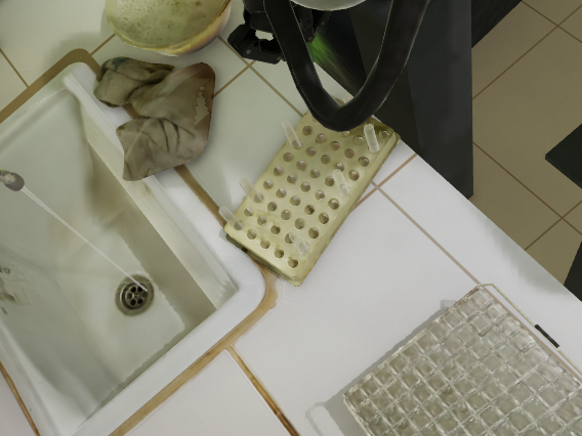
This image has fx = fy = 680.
Need depth of point x=522, y=351 from the camera. Tell me briefly.
Its depth is about 64.6 cm.

Less than 200 cm from the camera: is that where the cloth towel at x=120, y=81 is? (Y/N)
Y

How far away does point x=134, y=150 sit from the point where this was shot? Tell me briefly.
89.4 cm from the camera.

Which has the larger depth value, point x=69, y=349 or point x=467, y=319? Tell me briefly.
Probably point x=69, y=349.

